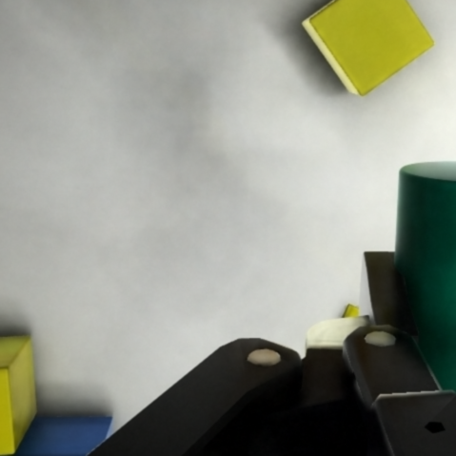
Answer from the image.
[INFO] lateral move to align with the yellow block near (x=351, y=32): Left: 1.8 cm.
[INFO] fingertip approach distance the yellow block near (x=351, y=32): 9.6 cm.
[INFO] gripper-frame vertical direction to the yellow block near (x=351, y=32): Up.
